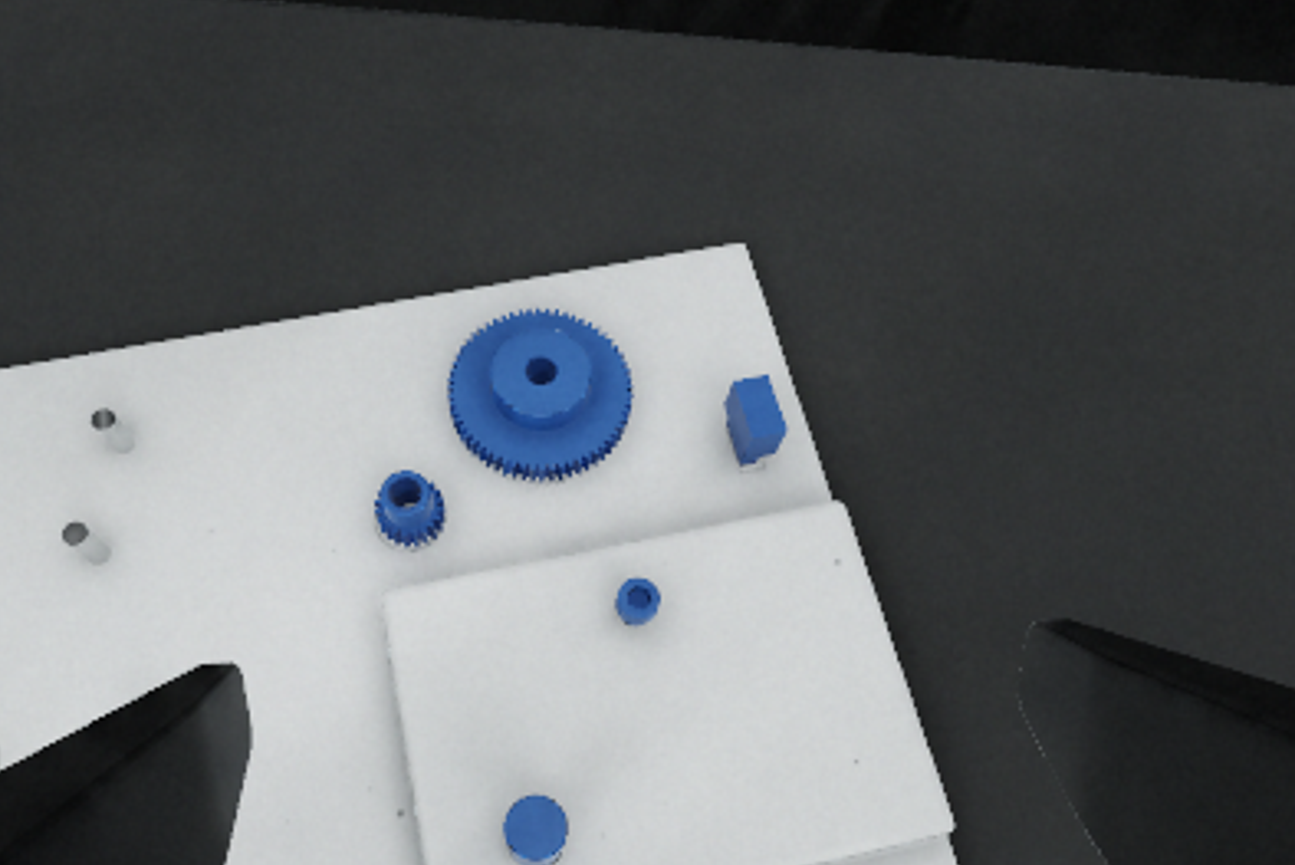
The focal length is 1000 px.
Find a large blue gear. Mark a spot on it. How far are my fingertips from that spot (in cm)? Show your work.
Where the fingertips would meet: at (638, 687), depth ≈ 11.2 cm
Large blue gear: at (514, 416), depth ≈ 32.9 cm
Forward = object depth − fingertip depth = 32.9 − 11.2 = 21.7 cm
Right of the fingertips ≈ -2.3 cm
Down from the fingertips ≈ -5.8 cm
Straight-line distance = √(forward² + right² + down²) = √(21.7² + (-2.3)² + (-5.8)²) = 22.6 cm
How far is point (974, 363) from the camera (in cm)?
36.6
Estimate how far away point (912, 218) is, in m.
0.39
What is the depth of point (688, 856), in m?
0.28
